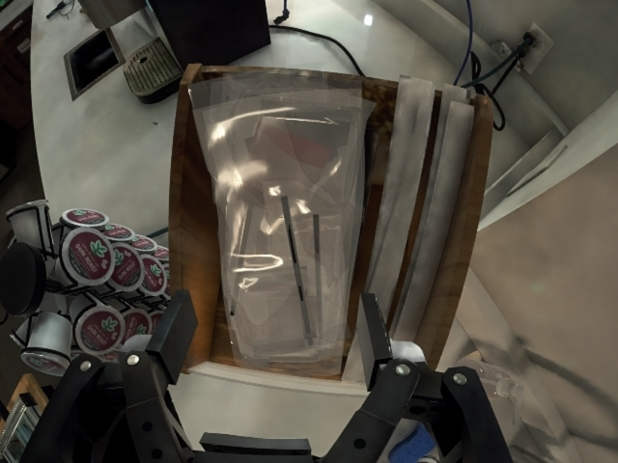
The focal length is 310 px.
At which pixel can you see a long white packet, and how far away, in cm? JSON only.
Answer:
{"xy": [434, 234], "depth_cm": 17.1}

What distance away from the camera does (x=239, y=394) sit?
1.544 ft

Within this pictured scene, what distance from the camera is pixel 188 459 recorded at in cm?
6.4

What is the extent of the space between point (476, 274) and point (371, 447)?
1.389 feet

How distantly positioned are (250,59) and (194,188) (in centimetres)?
61.6

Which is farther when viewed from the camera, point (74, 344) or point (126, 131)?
point (126, 131)

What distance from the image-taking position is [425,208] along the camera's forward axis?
17.0 cm

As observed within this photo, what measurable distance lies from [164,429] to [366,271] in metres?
0.204

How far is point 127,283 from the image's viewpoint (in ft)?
0.867

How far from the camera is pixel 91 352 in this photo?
0.218m

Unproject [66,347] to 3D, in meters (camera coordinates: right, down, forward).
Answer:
(-0.209, 0.100, 0.201)

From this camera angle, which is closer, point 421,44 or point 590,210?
point 590,210

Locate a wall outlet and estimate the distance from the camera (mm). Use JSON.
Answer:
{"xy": [537, 55], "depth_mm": 457}

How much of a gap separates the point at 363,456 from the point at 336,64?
734 millimetres

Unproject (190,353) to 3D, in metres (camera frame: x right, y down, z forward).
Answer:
(-0.080, 0.082, 0.191)

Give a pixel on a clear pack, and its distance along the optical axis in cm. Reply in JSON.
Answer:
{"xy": [314, 70], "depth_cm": 14.4}

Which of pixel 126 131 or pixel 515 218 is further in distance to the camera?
pixel 126 131

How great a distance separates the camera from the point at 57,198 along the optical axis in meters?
0.569

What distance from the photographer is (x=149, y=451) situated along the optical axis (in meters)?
0.058

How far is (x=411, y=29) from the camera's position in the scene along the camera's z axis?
2.248ft
